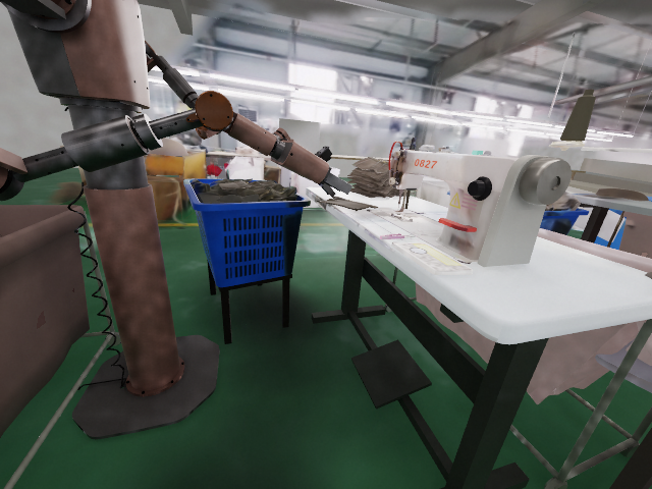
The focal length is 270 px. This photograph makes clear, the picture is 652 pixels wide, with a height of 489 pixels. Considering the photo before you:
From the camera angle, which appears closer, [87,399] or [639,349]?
[639,349]

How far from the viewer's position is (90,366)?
1.08 metres

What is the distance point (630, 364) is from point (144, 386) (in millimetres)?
1518

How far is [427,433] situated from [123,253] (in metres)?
1.19

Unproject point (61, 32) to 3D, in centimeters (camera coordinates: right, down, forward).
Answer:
(-57.3, -46.1, 58.3)

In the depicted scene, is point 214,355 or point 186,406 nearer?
point 186,406

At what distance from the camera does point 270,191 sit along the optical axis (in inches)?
51.87

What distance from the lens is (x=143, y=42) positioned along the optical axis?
0.82 metres

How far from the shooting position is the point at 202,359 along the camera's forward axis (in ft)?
4.05

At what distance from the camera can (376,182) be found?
1225 mm

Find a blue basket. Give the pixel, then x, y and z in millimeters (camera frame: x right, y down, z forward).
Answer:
(235, 257), at (-402, 57, 1197)

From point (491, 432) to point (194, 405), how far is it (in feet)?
3.23

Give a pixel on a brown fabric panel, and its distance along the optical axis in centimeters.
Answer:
(339,201), 109.8 centimeters

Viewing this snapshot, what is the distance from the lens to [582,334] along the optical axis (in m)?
0.78

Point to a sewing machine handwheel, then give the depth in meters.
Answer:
(537, 189), 0.475 meters

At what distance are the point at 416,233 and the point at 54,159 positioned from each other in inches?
29.53

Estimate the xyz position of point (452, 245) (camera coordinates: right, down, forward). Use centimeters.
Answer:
(30.6, 0.1, 64.8)

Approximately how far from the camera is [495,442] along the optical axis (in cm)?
69.5

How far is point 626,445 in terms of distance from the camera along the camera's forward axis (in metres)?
0.92

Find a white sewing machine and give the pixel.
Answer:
(504,226)

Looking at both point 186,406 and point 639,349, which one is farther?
point 186,406
